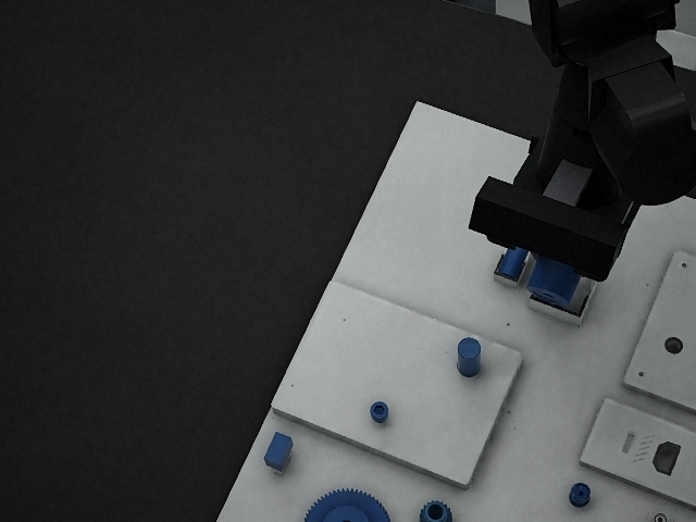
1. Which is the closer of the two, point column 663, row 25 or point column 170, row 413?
point column 663, row 25
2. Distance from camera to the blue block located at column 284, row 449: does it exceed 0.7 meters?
yep
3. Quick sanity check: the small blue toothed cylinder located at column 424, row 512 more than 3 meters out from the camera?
nope
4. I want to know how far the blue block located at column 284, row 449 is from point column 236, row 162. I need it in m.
0.25 meters
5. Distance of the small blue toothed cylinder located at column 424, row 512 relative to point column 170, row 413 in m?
0.20 meters
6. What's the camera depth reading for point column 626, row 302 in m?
1.25 meters
